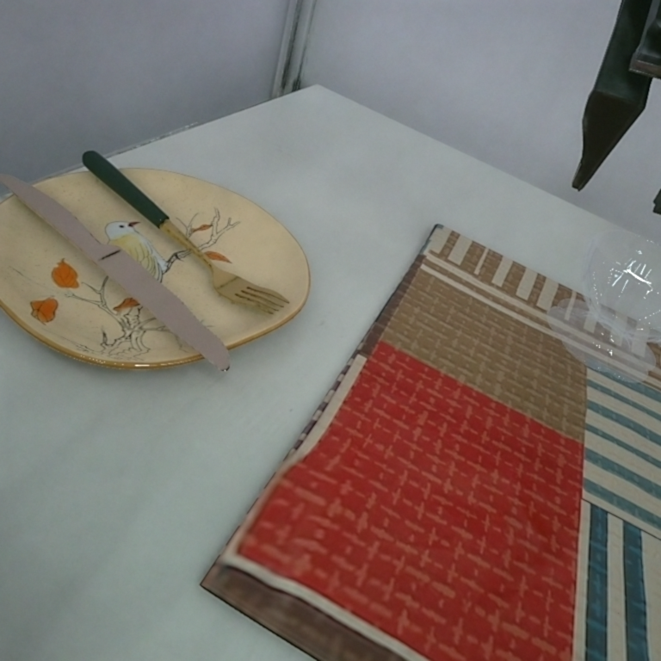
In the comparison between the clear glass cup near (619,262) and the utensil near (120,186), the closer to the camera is the utensil.
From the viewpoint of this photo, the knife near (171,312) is 0.30 m away.
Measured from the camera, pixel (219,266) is 0.37 m away.
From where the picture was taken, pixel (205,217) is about 0.40 m away.
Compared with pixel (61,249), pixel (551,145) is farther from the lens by 0.35 m.
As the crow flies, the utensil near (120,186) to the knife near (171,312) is 0.13 m.
